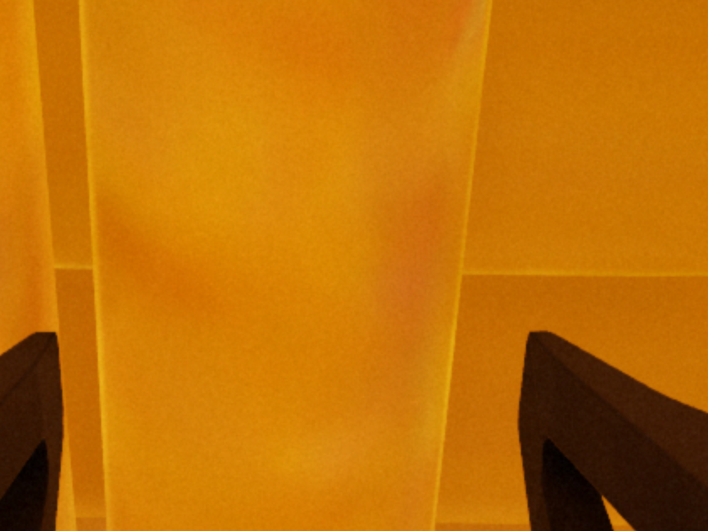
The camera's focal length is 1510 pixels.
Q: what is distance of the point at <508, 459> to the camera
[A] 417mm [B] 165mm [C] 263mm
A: C
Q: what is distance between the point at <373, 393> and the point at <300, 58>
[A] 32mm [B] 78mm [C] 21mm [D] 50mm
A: D
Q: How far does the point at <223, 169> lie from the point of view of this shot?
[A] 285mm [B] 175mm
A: B
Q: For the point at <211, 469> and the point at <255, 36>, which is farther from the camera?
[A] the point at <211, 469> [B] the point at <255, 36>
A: A
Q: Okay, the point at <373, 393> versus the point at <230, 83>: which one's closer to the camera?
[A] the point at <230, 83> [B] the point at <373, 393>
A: A
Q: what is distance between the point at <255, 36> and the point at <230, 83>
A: 6mm
